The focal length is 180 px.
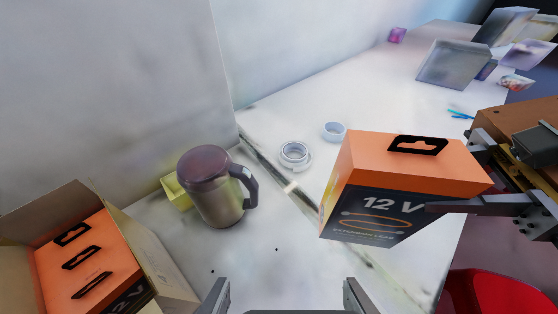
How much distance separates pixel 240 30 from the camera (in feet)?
2.278

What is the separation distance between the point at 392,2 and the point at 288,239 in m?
1.839

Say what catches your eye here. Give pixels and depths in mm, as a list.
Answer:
- white roll (304, 150): 668 mm
- jug (232, 206): 447 mm
- orange box (377, 202): 185 mm
- grey box (465, 56): 938 mm
- packed box (92, 258): 288 mm

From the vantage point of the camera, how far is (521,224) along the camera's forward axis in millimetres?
154

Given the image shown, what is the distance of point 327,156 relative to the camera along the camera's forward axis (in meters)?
0.688

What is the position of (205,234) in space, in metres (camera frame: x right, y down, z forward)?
(-0.203, 0.213, 0.492)

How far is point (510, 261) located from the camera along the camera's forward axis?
3.886ft

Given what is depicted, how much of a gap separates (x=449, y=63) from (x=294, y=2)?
2.984 feet

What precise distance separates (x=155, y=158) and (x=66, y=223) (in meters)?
0.235

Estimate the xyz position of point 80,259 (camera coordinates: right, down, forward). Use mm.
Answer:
(-319, 164, 287)

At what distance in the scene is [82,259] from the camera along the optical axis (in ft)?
0.928

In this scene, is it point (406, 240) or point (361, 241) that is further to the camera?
point (406, 240)

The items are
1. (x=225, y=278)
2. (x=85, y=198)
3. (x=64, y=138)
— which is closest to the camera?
(x=225, y=278)

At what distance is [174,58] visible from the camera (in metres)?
0.420

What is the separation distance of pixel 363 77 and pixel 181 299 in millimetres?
1328

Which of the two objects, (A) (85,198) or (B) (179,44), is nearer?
(A) (85,198)

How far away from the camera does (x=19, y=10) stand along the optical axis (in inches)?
10.20

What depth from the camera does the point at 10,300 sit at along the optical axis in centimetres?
22.8
